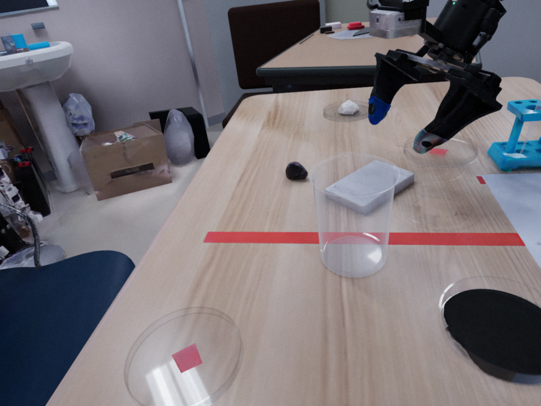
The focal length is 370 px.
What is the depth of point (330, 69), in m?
0.944
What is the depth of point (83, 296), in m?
0.792
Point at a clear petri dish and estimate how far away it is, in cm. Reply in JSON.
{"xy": [201, 367], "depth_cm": 28.4}
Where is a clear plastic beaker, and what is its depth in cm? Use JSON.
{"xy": [369, 191], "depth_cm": 36.1}
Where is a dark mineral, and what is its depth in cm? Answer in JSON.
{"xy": [292, 172], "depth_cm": 50.5}
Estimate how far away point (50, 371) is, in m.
0.639
